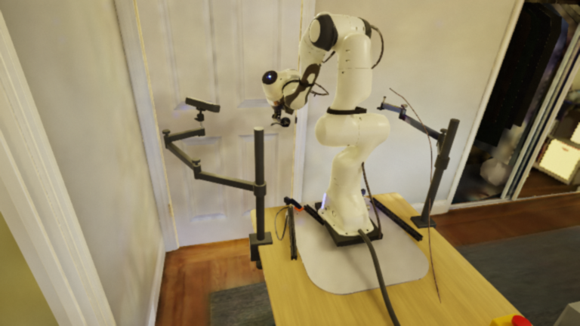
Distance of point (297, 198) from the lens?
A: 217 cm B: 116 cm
A: 217 cm
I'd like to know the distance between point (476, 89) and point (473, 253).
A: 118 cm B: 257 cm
A: 118 cm
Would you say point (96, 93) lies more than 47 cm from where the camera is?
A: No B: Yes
B: Yes
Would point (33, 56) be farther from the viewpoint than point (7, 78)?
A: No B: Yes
B: Yes
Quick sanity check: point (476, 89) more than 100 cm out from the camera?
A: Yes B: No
A: Yes
